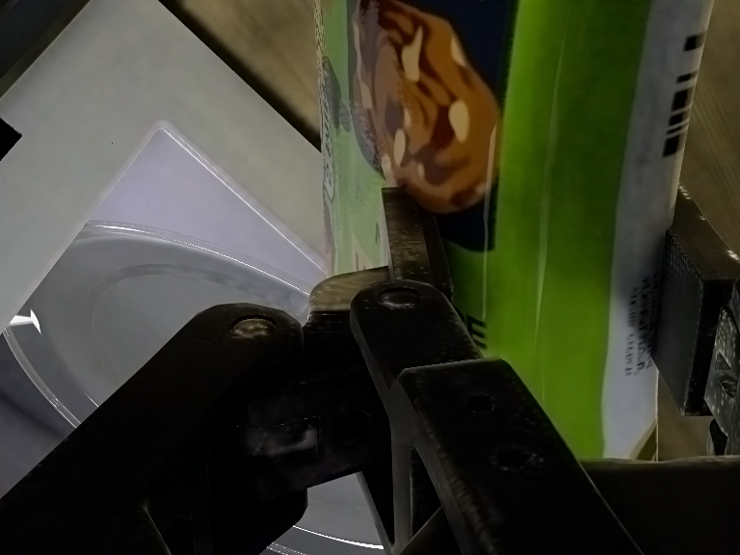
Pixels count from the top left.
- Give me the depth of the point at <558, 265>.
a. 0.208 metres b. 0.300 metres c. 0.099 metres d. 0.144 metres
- d.
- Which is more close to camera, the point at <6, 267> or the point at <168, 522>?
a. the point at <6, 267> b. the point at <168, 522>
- b.
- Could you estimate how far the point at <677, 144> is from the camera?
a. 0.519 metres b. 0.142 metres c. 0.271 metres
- b.
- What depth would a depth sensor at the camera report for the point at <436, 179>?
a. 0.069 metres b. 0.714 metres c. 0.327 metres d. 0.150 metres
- d.
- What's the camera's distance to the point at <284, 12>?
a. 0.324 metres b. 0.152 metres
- a.
